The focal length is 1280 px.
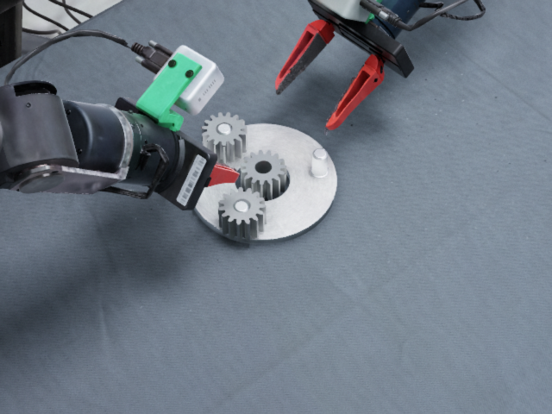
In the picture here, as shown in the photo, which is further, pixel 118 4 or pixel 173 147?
pixel 118 4

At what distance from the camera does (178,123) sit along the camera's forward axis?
103.4 centimetres

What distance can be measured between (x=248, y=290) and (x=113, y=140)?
22.3 cm

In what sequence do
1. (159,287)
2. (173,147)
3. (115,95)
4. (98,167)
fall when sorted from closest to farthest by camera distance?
(98,167), (173,147), (159,287), (115,95)

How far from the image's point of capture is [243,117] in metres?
1.238

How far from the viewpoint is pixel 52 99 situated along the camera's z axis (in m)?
0.909

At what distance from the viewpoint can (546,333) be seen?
1.086 meters

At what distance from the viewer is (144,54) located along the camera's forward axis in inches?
41.35

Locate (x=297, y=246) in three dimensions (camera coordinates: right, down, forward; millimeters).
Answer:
(19, 35, 1144)

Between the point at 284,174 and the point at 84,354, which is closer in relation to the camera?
the point at 84,354

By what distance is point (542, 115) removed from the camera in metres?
1.238

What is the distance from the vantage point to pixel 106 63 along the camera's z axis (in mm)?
1284

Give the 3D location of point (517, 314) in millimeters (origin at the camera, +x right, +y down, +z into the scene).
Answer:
(207, 92, 1098)

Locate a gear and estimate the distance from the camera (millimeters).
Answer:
(246, 226), 1120 millimeters

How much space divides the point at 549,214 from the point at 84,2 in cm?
166.3

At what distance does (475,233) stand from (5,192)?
0.432 metres

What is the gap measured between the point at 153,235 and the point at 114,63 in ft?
0.727

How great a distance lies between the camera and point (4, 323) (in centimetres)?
109.5
